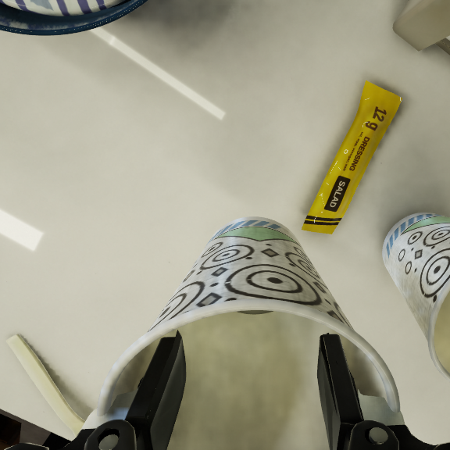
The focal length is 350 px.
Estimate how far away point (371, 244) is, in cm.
27.8
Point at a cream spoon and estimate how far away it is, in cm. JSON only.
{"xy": [55, 395], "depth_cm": 29.4}
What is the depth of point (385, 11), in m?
0.23
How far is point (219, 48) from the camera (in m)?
0.24
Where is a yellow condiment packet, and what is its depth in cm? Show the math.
Location: (341, 184)
Opposite edges: (321, 232), (384, 89)
Size in the image = sqrt((384 - 321)**2 + (232 - 89)**2) = 156 px
Actual size ~ 10.8 cm
Distance from the camera = focal length * actual size / size in the image = 350 * 10.8 / 156 = 24.2 cm
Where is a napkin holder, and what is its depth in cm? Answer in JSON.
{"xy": [412, 24], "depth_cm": 21.5}
